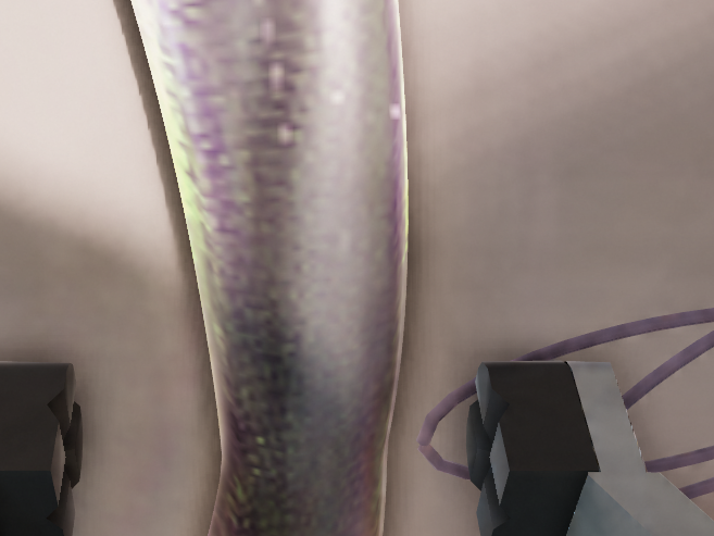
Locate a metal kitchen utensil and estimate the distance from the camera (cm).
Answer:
(308, 363), 13.9 cm

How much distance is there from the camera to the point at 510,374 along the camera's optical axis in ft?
0.42

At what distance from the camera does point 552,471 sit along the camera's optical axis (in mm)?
119

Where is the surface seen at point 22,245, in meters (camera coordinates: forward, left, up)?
(0.142, 0.044, 0.003)

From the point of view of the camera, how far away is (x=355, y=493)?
0.488 ft

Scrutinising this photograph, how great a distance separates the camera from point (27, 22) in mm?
132

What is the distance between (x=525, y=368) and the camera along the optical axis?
130mm

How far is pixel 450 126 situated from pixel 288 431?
44 mm

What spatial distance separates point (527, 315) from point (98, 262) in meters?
0.06

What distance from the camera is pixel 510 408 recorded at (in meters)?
0.12

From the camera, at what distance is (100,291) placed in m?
0.14

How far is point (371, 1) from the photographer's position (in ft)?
0.41

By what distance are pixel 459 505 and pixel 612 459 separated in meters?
0.04

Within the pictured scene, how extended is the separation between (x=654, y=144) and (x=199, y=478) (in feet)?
0.25

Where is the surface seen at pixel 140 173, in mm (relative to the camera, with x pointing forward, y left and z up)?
(140, 28, 12)
